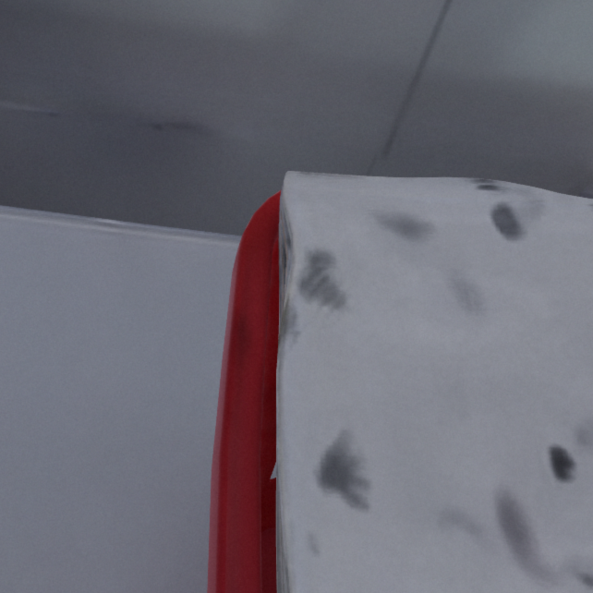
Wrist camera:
camera to pixel column 375, row 568 distance pls
A. 19 cm
B. 34 cm
C. 60 cm
D. 11 cm

A

Say how far pixel column 482, row 273 is from pixel column 375, row 568.
A. 27 cm
B. 41 cm
C. 17 cm
D. 11 cm

D

How far back from the lens is pixel column 468, row 424?
A. 12 cm
B. 83 cm
C. 22 cm
D. 43 cm

C

Camera distance of pixel column 277, row 378?
A. 22 cm
B. 13 cm

A

What is the depth separation between pixel column 249, row 562 and pixel column 482, row 273, the farther of the two?
A. 6 cm
B. 9 cm
C. 4 cm

A

distance from camera to pixel column 333, row 424?
A. 10 cm
B. 22 cm

B

Estimate depth: pixel column 258, row 359.
A. 55 cm
B. 17 cm
C. 37 cm
D. 25 cm

D

Estimate the real-world distance between pixel column 468, row 424 and pixel column 333, row 424.
A. 6 cm
B. 3 cm
C. 4 cm

C

